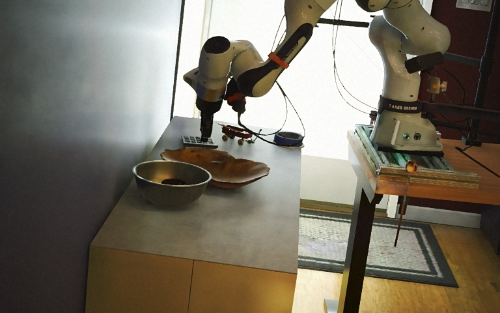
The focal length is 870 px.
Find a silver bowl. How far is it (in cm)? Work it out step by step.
Pixel: (195, 176)
Edges: (136, 183), (206, 183)
Span in pixels = 206 − 136 = 70 px
Physical span ≈ 16.9 cm
Distance = focal length × physical span ÷ span in pixels = 870 × 16.9 ÷ 70 = 210.0 cm
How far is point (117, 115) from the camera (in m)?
2.038
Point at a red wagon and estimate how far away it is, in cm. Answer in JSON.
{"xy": [248, 137], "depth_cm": 271.8}
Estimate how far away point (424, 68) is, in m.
1.884
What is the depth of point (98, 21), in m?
1.664
